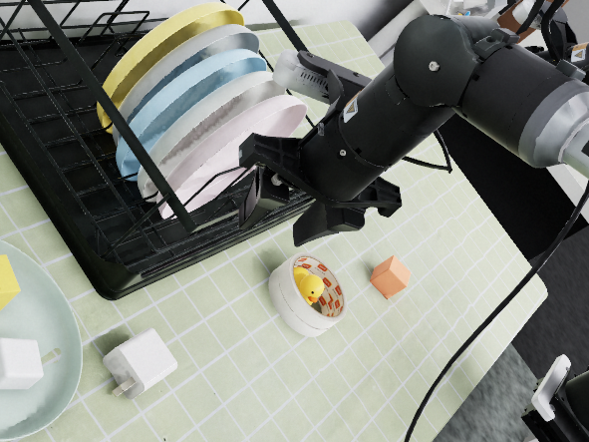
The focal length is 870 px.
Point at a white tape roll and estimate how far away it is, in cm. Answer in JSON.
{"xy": [337, 286], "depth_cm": 101.1}
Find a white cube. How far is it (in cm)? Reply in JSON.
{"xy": [17, 355], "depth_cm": 67.0}
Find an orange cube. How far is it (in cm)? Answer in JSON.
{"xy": [396, 277], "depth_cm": 111.2}
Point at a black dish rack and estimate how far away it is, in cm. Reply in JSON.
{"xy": [153, 170], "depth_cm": 74.8}
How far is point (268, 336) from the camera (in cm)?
93.4
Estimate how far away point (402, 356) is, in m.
1.085
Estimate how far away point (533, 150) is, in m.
0.519
